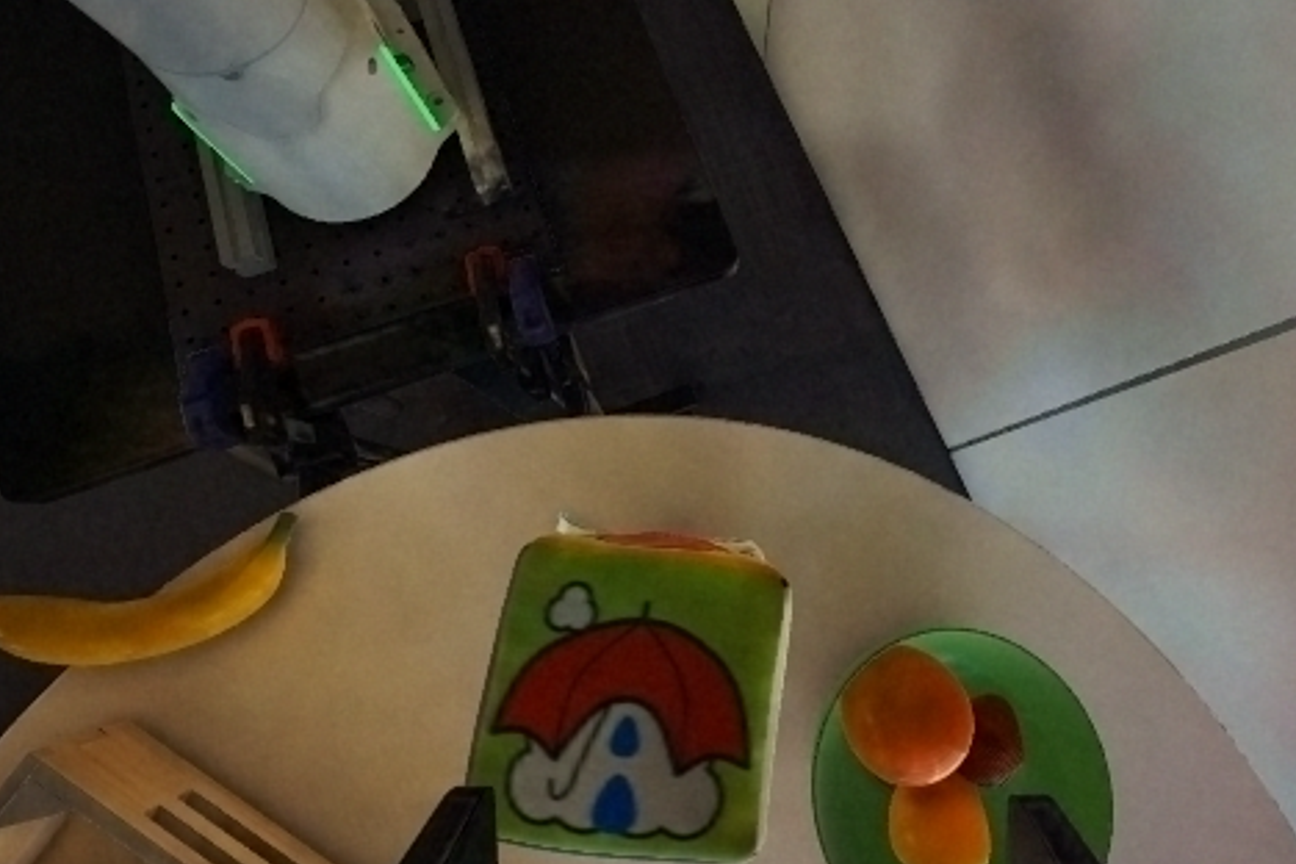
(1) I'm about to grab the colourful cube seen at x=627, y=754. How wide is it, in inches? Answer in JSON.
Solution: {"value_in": 3}
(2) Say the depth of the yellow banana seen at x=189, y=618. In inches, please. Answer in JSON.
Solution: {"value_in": 14}
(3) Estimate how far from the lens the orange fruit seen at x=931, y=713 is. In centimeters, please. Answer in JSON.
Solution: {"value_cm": 31}
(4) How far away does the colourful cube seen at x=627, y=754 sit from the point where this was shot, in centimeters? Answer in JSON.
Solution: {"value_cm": 16}
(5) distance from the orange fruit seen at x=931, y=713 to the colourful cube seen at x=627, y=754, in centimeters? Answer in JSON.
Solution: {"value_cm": 21}
